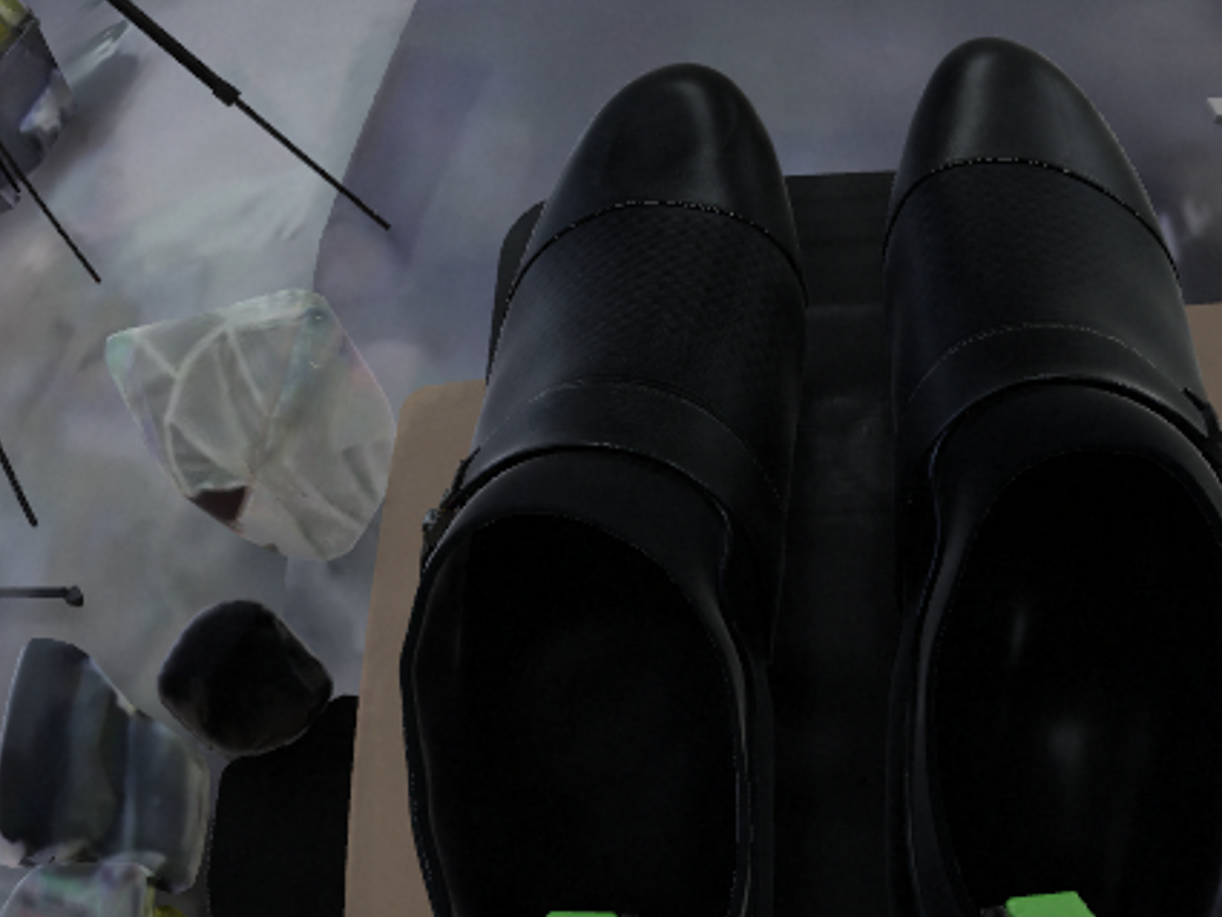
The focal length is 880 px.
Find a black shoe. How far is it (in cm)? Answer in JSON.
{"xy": [619, 803], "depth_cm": 19.4}
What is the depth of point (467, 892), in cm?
17.1
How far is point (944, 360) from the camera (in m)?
0.167
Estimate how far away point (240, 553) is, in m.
1.398
